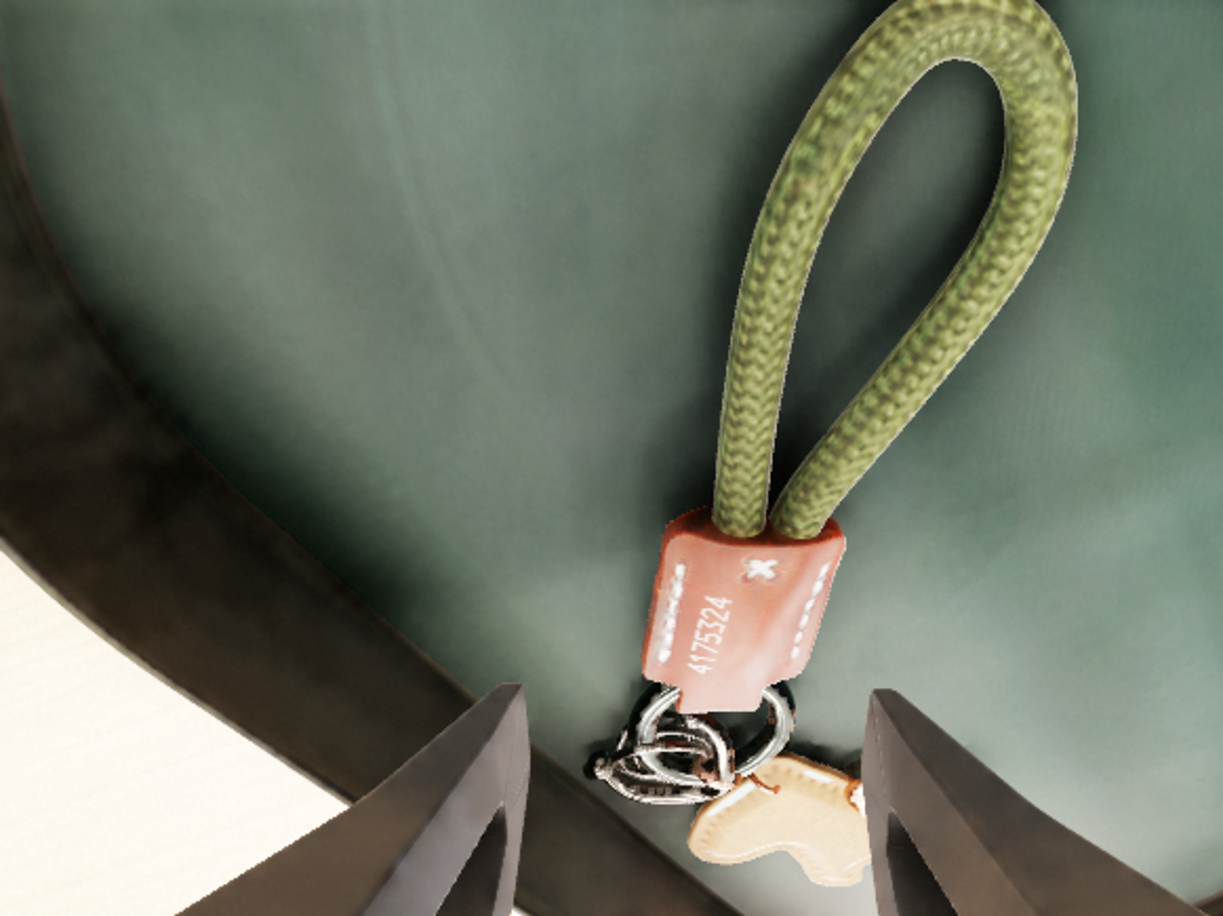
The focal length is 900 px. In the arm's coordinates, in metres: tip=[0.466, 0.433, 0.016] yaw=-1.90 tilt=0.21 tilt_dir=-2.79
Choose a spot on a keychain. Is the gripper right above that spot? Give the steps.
Keychain: pixel (723, 658)
Where the gripper would land: (678, 620)
Gap right in the picture ≈ 0.006 m
Gap up in the picture ≈ -0.008 m
Picture right, in the arm's axes = (cos(yaw), sin(yaw)) = (cos(-1.90), sin(-1.90)) = (-0.323, -0.946)
Picture up, in the arm's axes = (-sin(yaw), cos(yaw)) = (0.946, -0.323)
Move = gap right × picture right + gap up × picture up = 0.006 × (-0.323, -0.946) + (-0.008) × (0.946, -0.323) = (-0.010, -0.003) m
Target = tip + move = (0.466, 0.433) + (-0.010, -0.003) = (0.456, 0.430) m
Length of the move = √((-0.010)² + (-0.003)²) = 0.010 m
Lined up (within 0.02 m)? 0.010 < 0.02, so yes
